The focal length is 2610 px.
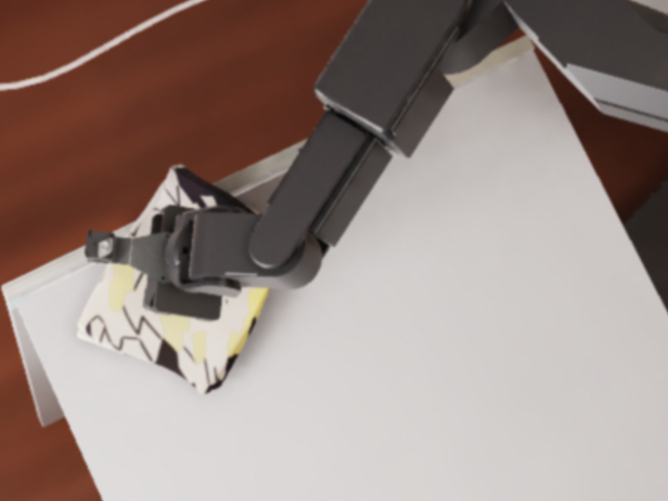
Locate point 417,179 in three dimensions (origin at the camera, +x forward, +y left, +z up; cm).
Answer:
(264.2, -8.4, 7.2)

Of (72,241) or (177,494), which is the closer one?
(177,494)

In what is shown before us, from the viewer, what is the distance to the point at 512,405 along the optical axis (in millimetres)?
2594

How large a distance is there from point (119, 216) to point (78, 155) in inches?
3.84

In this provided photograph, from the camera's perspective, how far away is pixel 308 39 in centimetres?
343.5

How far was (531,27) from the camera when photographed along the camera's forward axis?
7.491 ft

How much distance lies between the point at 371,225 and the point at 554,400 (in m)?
0.255

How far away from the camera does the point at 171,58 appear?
11.210 ft

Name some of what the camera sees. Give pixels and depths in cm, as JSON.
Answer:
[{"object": "white power cord", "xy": [5, 86], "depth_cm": 338.7}]

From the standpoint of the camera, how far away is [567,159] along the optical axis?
8.716 ft

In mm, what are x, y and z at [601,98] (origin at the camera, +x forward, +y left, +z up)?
(2274, -233, 132)

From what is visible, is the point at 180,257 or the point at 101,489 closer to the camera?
the point at 180,257

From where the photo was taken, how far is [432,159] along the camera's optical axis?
2.648 meters

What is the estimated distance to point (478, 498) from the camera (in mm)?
2570

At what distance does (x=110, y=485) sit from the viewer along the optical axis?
255.0 cm

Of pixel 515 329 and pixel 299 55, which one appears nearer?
pixel 515 329

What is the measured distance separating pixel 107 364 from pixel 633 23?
2.149 feet
